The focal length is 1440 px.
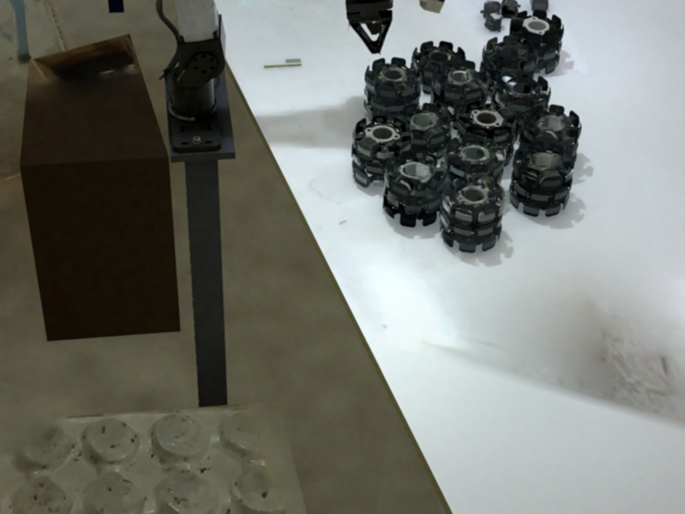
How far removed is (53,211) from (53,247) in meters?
0.091

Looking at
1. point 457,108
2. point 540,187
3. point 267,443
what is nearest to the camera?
point 540,187

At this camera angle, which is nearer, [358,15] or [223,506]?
[358,15]

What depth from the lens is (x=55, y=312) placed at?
9.378 ft

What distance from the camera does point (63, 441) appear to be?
227.8 cm

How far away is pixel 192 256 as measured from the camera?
2329mm

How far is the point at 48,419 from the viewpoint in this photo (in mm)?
2311

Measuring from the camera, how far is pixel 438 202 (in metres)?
1.979

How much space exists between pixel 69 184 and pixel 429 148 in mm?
836

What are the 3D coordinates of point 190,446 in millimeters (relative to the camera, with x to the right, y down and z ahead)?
(-241, 300, 2277)

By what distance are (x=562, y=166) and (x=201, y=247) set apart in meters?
0.633

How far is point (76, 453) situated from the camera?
2260 mm

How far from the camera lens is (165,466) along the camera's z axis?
2245mm

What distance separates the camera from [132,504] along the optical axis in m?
2.187

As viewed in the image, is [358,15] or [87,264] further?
[87,264]

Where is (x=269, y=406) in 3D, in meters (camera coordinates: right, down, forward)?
(-0.118, 0.244, 2.345)

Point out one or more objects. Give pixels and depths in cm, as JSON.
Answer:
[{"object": "black stator", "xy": [557, 115], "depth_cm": 208.7}, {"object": "cardboard carton", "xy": [107, 207], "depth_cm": 270.1}]

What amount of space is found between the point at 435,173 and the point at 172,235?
0.918 m
